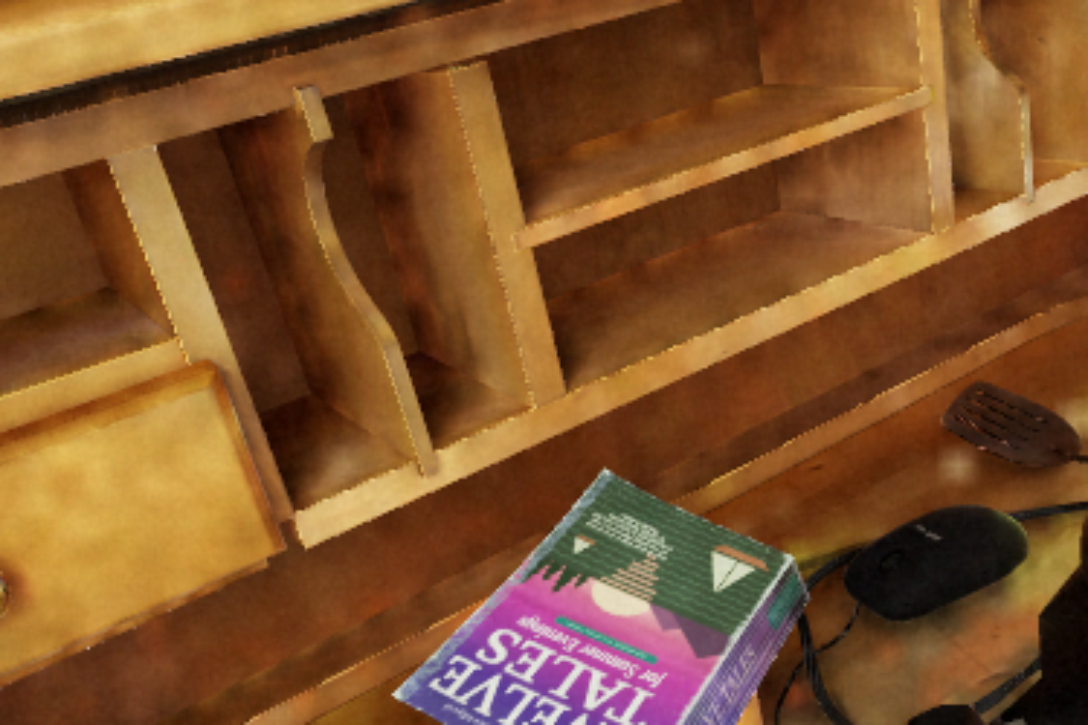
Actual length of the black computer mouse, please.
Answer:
10.1 cm.
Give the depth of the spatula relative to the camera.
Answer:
75.1 cm.
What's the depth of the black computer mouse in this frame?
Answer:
61.5 cm.
